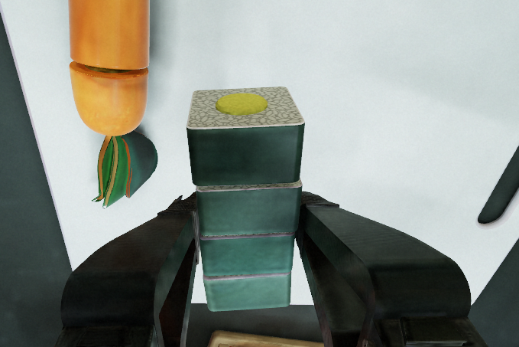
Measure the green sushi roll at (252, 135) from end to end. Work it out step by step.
Physical size ≈ 3.6 cm
Endpoints: (187, 139), (304, 133)
Size in pixels = sqrt((304 - 187)^2 + (139 - 133)^2) = 117 px
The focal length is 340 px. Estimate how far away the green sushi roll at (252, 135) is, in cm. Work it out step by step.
Distance = focal length * physical size / size in pixels = 340 * 3.6 / 117 = 10.5 cm
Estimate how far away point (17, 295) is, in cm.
30.6
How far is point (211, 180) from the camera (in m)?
0.114
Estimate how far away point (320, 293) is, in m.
0.111
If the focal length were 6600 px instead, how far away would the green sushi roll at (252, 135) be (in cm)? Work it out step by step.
Distance = focal length * physical size / size in pixels = 6600 * 3.6 / 117 = 203.1 cm
